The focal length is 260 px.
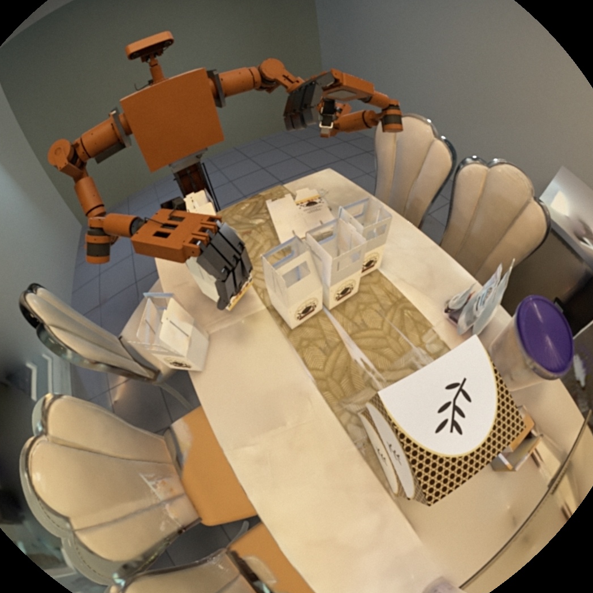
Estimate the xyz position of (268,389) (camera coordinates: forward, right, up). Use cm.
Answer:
(57.9, -6.4, -22.1)

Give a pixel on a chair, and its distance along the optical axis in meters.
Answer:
(109,479), 0.370 meters

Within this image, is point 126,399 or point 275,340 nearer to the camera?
point 275,340

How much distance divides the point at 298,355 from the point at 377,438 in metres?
0.28

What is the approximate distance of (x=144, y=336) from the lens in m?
0.49

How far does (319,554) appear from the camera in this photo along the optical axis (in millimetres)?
346

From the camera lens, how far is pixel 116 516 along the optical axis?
1.009ft

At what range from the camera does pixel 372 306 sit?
679 mm

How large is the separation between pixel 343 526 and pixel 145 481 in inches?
20.36

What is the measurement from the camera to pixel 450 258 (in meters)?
0.75

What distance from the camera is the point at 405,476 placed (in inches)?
12.58

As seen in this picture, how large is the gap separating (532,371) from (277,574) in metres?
0.89

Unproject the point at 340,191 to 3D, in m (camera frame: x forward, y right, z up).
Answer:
(0.991, 0.188, 0.435)

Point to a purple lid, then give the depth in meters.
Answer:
[549,340], 0.370 meters

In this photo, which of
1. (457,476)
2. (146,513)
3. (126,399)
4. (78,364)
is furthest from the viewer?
(126,399)

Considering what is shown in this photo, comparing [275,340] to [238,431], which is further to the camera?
[275,340]

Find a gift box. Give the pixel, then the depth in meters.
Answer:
(303, 295), 0.582 meters

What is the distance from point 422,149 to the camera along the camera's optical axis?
0.87 m

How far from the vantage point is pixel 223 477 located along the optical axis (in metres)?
0.65

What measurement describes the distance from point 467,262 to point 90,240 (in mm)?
1321
